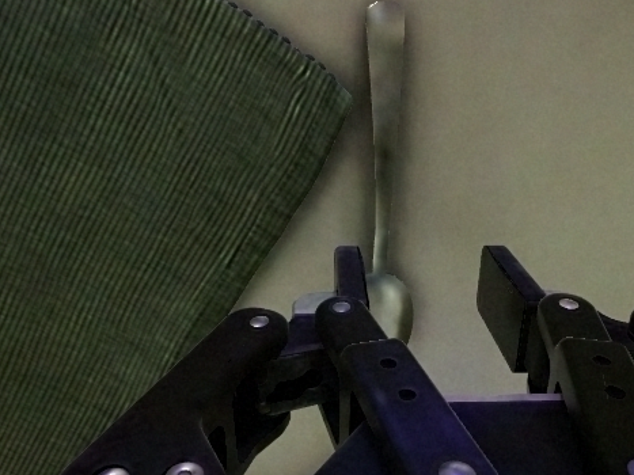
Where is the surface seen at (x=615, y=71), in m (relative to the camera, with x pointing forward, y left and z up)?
(0.226, -0.122, 0.068)

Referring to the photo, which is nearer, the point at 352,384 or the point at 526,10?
the point at 352,384

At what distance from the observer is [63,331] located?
0.257 meters

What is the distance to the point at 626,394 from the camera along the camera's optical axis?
88mm

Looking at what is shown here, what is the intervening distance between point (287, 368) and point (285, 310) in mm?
139

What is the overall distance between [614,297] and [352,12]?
176 millimetres

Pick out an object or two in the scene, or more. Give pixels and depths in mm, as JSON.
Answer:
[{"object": "silver utensil", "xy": [383, 40], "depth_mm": 213}]

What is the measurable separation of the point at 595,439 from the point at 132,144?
0.200 metres

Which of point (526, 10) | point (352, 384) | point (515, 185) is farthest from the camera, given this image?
point (515, 185)

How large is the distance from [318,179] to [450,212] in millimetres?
60

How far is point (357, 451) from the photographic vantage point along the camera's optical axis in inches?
3.42

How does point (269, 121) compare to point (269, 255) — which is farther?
point (269, 255)

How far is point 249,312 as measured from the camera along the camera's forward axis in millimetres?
124

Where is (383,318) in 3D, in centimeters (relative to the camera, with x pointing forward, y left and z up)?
(25.9, -3.1, -3.7)

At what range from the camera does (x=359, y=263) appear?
0.508 ft

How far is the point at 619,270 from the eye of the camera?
0.256m

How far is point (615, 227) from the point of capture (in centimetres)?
24.9

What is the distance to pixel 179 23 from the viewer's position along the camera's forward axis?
0.214 meters
